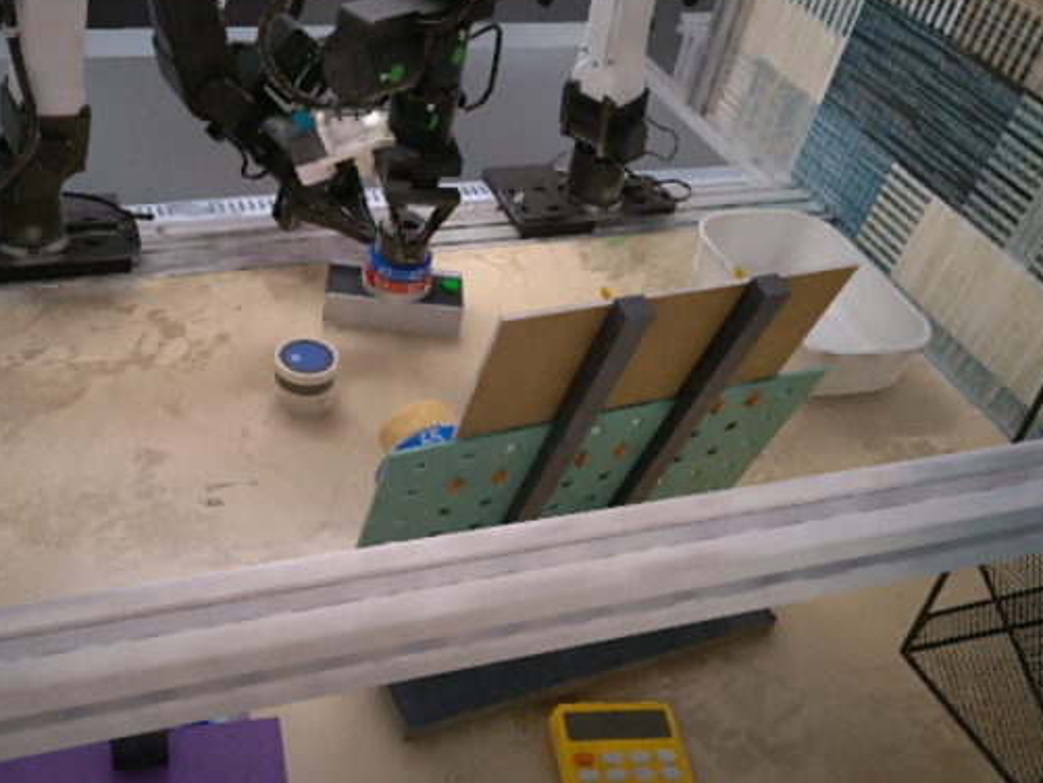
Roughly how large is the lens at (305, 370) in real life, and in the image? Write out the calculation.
Physical size ≈ 6.8 cm
Edge pixels: (301, 416), (308, 337)
Size in the image = √((308 − 301)² + (416 − 337)²) = 79 px
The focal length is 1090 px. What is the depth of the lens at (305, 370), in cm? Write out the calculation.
Depth = focal length × physical size ÷ size in the image = 1090 × 6.8 ÷ 79 = 93.8 cm
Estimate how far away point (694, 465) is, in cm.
78.0
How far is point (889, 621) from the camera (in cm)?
83.9
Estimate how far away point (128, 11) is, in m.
2.213
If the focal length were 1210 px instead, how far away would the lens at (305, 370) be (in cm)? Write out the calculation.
Depth = focal length × physical size ÷ size in the image = 1210 × 6.8 ÷ 79 = 104.2 cm
